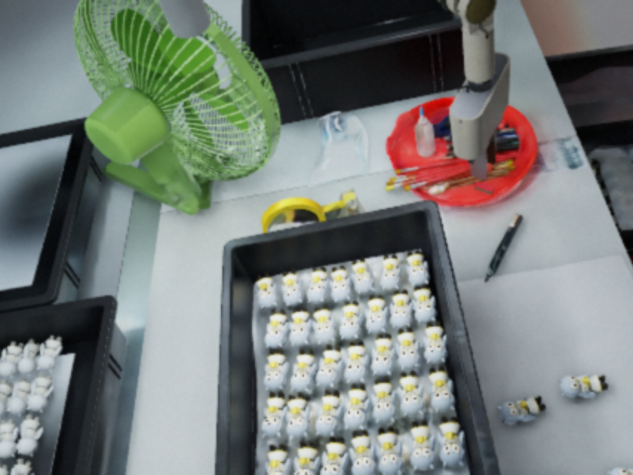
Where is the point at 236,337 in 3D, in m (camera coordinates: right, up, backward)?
(-0.106, -0.132, -0.910)

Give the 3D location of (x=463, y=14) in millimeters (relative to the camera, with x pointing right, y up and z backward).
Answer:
(190, 289, -883)

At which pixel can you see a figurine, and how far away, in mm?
(408, 352), 881 mm

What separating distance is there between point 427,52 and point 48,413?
2.936 ft

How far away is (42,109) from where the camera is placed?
5.280ft

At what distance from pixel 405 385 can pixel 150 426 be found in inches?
16.05

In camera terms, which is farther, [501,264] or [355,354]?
[501,264]

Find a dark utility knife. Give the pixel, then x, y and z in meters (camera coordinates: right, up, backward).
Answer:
(518,218), at (0.330, 0.030, -1.112)

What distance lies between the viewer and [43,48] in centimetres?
177.9

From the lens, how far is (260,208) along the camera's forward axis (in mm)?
1263

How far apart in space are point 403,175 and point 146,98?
45.3 cm

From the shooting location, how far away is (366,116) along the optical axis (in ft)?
4.46

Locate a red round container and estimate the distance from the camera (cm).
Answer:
(513, 120), 124.4 cm

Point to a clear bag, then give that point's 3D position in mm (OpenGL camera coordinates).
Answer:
(343,146), at (51, 174, -1304)

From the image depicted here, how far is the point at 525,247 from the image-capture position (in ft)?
3.56

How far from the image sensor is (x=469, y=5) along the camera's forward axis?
2.865ft

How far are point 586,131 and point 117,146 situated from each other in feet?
3.19

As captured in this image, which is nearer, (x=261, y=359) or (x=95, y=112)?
(x=261, y=359)

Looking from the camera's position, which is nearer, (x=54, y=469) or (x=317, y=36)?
(x=54, y=469)

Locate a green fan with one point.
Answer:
(181, 71)

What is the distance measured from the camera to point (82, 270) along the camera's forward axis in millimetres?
1255

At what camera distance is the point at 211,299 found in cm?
115.6
